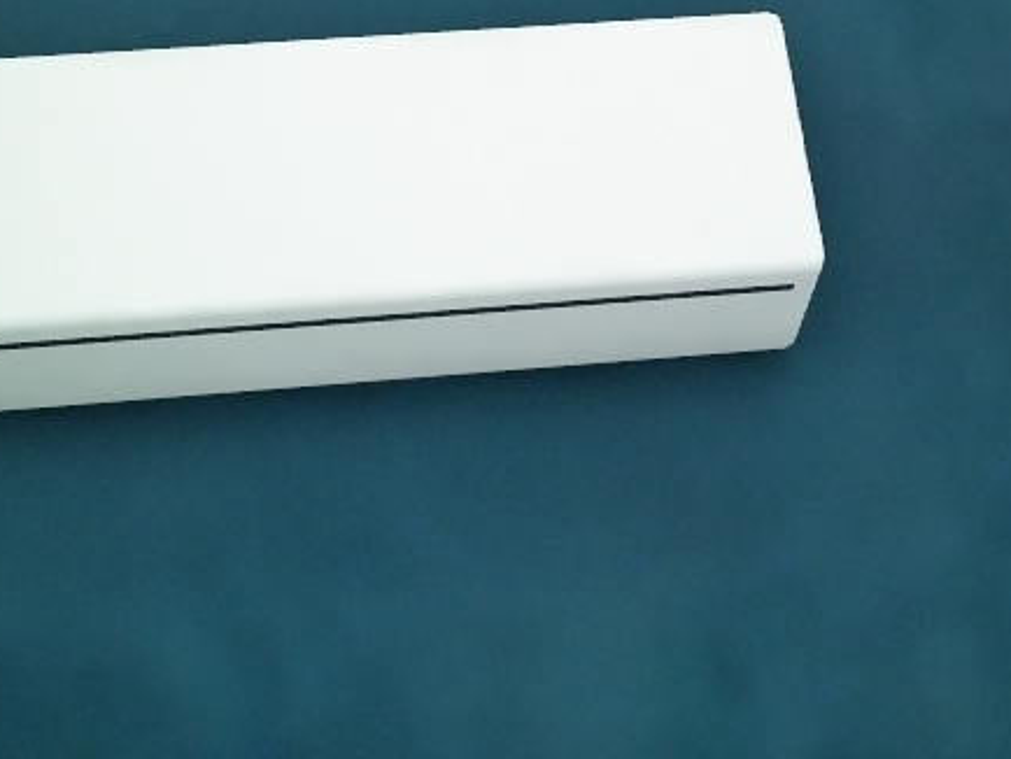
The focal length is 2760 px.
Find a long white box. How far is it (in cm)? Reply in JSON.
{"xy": [471, 182], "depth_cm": 28.3}
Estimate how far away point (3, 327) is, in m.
0.27
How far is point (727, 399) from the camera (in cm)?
30.0
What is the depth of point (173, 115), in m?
0.28
